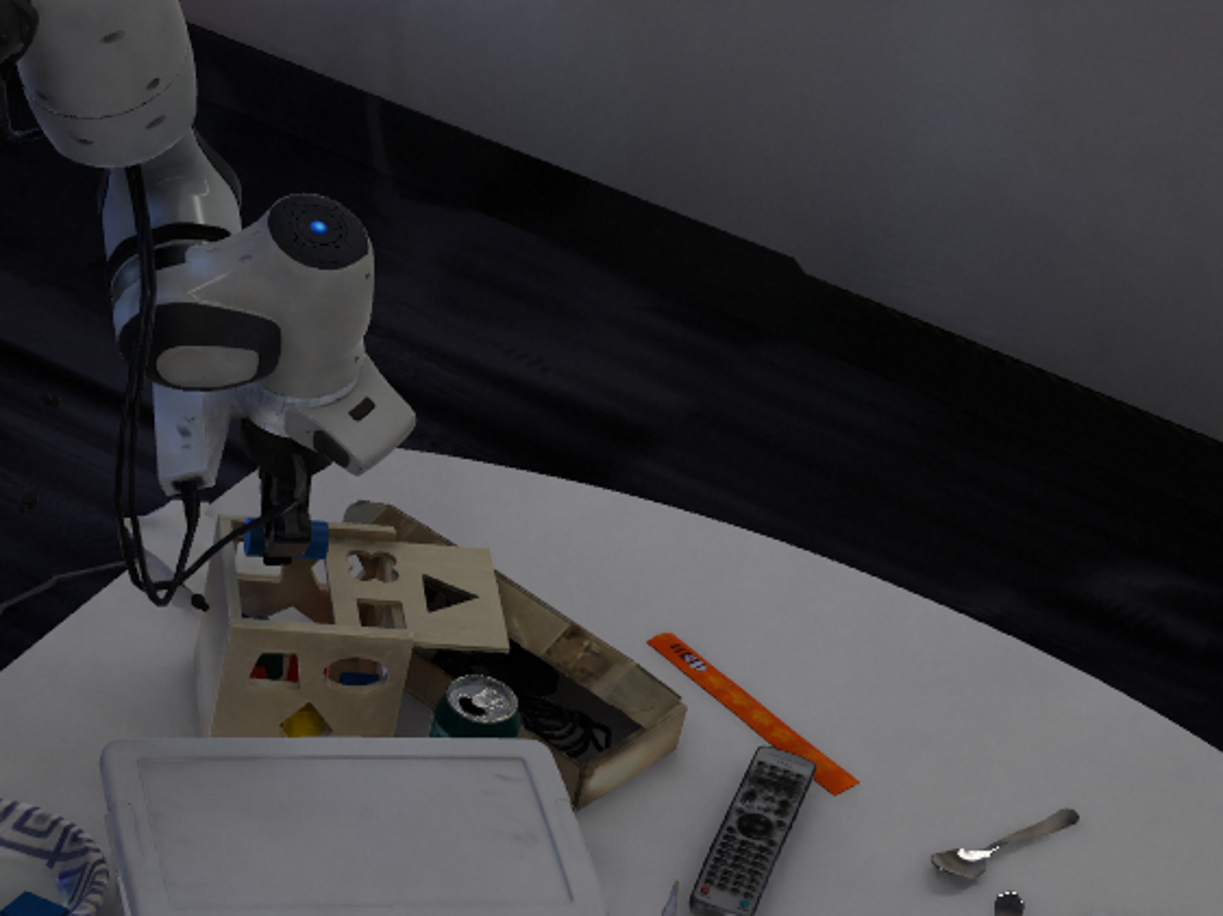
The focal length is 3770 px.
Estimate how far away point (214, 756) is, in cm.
266.8
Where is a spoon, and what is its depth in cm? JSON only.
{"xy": [969, 864], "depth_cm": 290.9}
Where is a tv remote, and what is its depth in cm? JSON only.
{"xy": [734, 845], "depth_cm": 285.0}
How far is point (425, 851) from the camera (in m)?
2.626
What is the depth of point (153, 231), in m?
2.572
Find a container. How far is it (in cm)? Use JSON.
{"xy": [477, 821], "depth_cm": 266.2}
